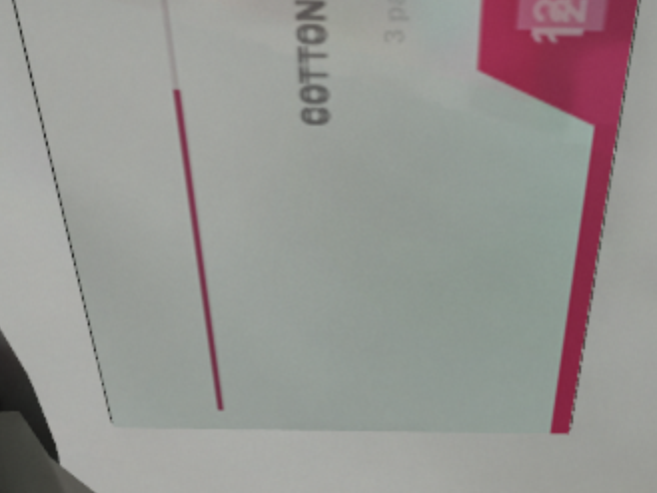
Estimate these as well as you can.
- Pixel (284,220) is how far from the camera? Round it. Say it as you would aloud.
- six inches
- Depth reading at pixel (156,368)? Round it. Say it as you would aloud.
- seven inches
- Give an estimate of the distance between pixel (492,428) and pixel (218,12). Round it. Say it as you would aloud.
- three inches
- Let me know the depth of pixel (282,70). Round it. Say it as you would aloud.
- five inches
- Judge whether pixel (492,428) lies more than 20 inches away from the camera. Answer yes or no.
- no
